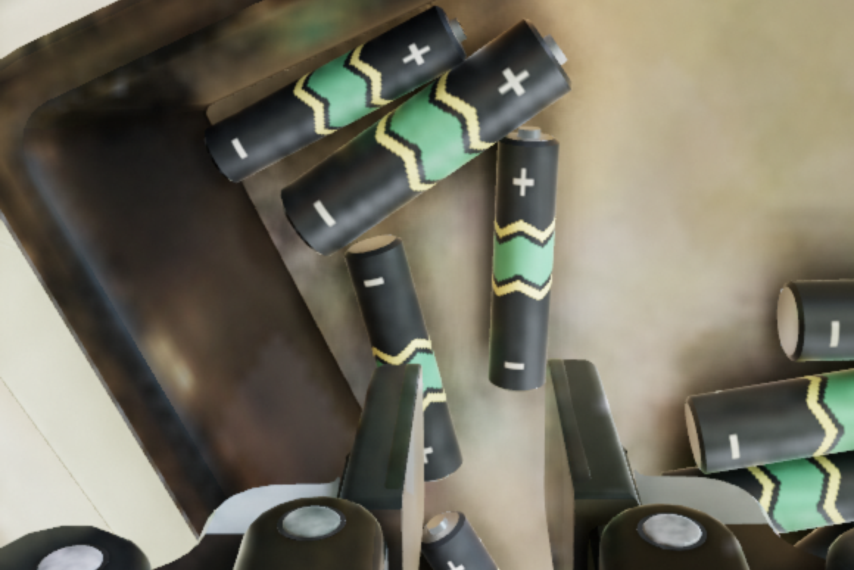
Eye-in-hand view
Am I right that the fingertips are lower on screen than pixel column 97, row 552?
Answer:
no
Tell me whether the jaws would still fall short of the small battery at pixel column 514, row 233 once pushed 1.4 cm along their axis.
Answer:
yes
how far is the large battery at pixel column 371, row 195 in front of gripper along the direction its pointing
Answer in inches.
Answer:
1 in
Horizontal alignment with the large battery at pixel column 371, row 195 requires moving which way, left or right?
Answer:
left
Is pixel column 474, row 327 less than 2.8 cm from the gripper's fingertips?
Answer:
no
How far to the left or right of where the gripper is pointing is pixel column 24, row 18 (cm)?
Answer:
8 cm left
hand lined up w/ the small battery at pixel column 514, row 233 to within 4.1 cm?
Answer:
yes
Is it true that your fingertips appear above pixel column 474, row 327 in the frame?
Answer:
no
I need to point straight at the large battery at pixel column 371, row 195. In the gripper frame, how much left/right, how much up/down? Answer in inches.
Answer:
1 in left, 1 in up
